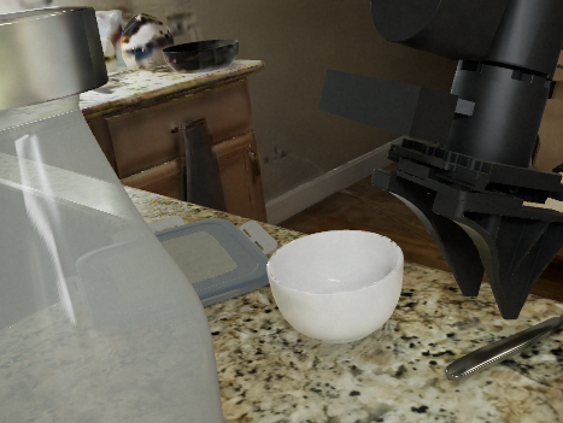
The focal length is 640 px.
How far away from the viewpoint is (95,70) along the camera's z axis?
16.9 cm

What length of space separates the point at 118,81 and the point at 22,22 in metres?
1.758

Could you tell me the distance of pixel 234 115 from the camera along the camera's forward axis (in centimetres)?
189.7

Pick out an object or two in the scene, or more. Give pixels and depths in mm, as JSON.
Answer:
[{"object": "dark bowl", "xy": [175, 57], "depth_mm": 1782}, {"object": "dinner knife", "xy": [464, 364], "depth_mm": 437}, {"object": "white bowl", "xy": [352, 269], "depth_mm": 552}, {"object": "wooden drawer", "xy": [154, 141], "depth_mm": 1711}]

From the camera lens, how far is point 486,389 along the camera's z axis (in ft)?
1.388

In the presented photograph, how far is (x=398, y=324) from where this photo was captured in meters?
0.507

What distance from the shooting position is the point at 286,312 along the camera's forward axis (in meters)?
0.485

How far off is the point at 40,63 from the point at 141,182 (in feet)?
5.193

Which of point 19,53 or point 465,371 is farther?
point 465,371

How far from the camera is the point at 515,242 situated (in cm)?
39.3

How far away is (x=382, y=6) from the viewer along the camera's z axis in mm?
341

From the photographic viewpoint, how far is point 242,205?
2.004m

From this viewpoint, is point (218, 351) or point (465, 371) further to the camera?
point (218, 351)

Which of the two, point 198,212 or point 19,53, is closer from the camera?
point 19,53

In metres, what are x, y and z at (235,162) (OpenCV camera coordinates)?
(-0.140, -0.151, 1.948)

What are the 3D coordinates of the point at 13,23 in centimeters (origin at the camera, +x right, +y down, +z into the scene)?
(-6.3, -4.4, 15.0)

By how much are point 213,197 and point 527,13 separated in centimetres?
155.7

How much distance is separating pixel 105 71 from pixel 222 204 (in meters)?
1.727
